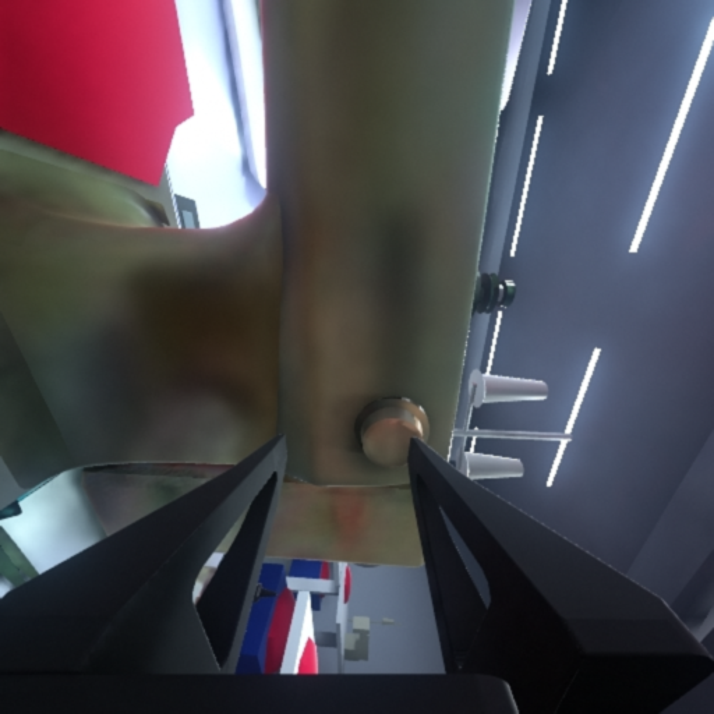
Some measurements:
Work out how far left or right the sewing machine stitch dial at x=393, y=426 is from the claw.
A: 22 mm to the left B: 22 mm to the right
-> B
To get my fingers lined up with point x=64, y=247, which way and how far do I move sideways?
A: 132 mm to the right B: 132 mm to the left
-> B
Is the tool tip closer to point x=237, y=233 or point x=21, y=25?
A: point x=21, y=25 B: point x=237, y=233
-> B
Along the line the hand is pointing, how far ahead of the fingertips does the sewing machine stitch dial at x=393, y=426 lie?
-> 10 mm.
